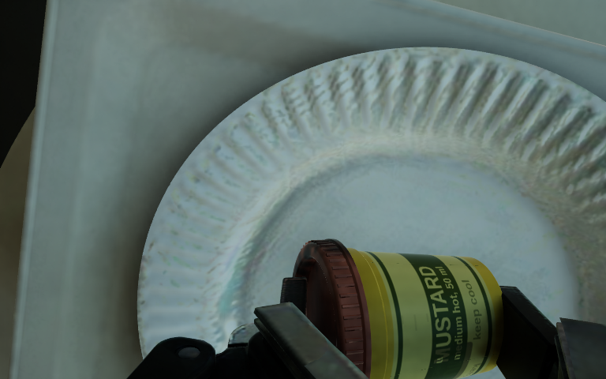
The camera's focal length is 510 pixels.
what is distance of the point at (319, 313) to the camera
Answer: The point at (319, 313) sits about 157 millimetres away.
Looking at this photo, is the point at (451, 309) or the point at (477, 245) farther from where the picture was taken?
Answer: The point at (477, 245) is the more distant one.
What's the depth of the point at (503, 347) in this frame?
Answer: It's roughly 149 millimetres from the lens.
How far from the camera would you say the point at (357, 212) is?
Answer: Maybe 208 millimetres.
How distant is the point at (319, 313) from the point at (503, 347)?
Answer: About 54 millimetres.
How far off is the point at (162, 106) from the point at (451, 309)?
Answer: Estimated: 132 millimetres.
Estimate the camera's range to the point at (185, 212).
Answer: Looks like 196 millimetres.
